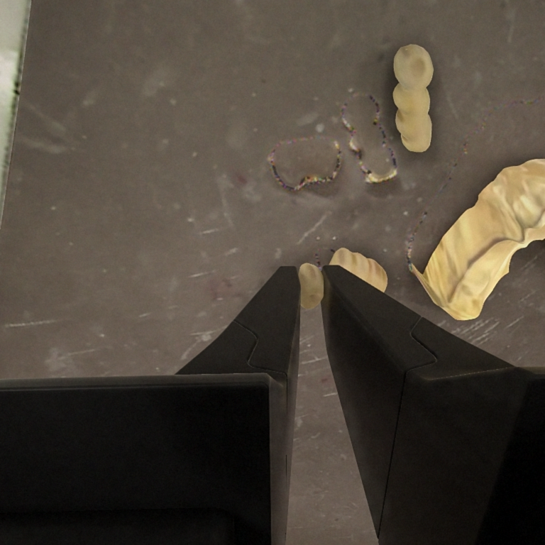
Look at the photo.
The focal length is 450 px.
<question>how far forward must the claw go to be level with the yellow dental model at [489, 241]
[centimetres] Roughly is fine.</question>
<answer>2 centimetres.</answer>
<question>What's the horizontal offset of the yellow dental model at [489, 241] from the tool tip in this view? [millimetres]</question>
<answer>Right 54 millimetres.</answer>
